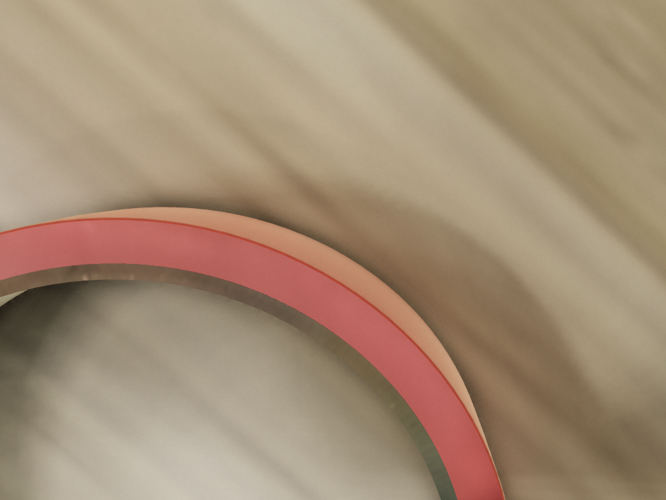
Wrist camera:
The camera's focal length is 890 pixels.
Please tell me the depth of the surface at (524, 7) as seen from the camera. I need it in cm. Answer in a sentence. From the look of it, the surface at (524, 7) is 11.8 centimeters from the camera.
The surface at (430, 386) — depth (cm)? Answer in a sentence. The distance from the camera to the surface at (430, 386) is 10.1 centimeters.
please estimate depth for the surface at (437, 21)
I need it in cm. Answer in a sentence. The z-distance from the camera to the surface at (437, 21) is 11.9 centimeters.
